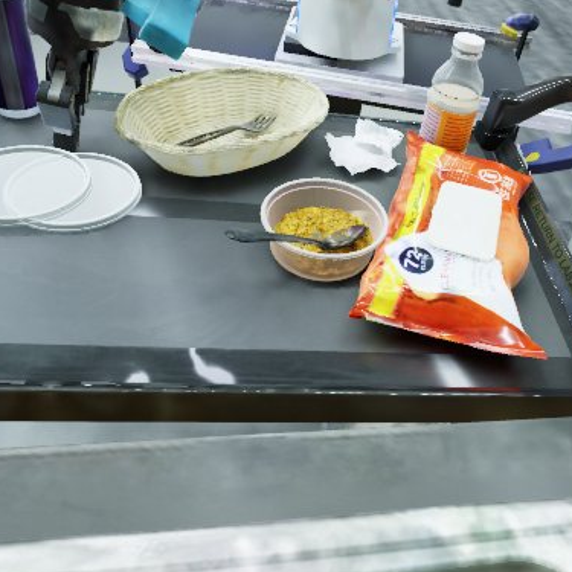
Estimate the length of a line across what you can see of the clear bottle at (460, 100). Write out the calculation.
Real span ≈ 6.2 cm
Edges: (428, 90), (480, 106)
Span in pixels = √((480 - 428)² + (106 - 90)²) = 54 px
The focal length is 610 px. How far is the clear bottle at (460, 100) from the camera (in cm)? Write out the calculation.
Distance = focal length · real span / span in pixels = 610 · 6.2 / 54 = 70.0 cm
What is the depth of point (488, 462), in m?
0.395
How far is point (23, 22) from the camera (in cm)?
61.5
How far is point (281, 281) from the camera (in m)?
0.540
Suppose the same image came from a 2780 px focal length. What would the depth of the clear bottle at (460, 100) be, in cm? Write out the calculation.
Distance = focal length · real span / span in pixels = 2780 · 6.2 / 54 = 319.2 cm
